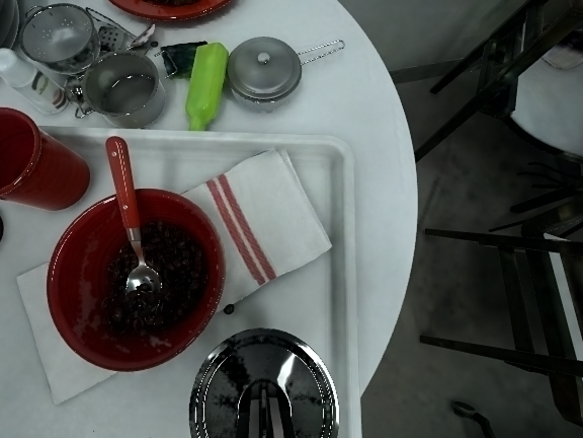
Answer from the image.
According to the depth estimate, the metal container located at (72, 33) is 0.284 m from the camera.
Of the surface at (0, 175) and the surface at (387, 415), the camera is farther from the surface at (387, 415).
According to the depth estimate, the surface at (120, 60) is 0.271 m from the camera.
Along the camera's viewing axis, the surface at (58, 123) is 0.267 m out.
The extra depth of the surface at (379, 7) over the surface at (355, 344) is 0.592 m.
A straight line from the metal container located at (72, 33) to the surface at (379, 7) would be 0.917 m long.
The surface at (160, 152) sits 0.274 m from the camera.
